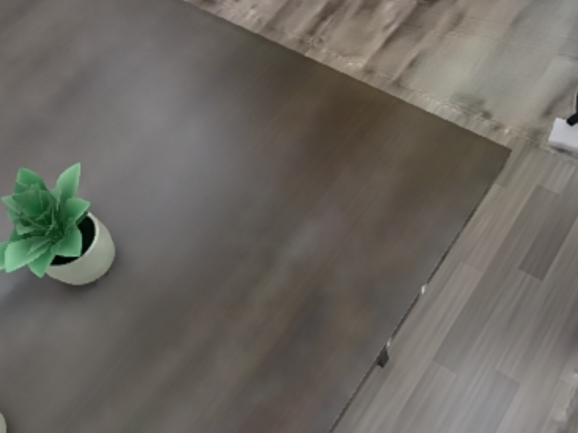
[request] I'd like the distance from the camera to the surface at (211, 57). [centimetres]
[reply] 61
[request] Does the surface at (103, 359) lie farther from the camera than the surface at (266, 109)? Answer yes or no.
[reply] no
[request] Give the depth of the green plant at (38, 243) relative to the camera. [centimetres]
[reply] 42
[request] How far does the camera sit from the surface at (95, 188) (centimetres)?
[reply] 52
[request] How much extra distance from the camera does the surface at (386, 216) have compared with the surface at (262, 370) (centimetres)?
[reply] 6
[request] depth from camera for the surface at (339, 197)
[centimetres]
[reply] 48
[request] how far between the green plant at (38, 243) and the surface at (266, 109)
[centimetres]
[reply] 26
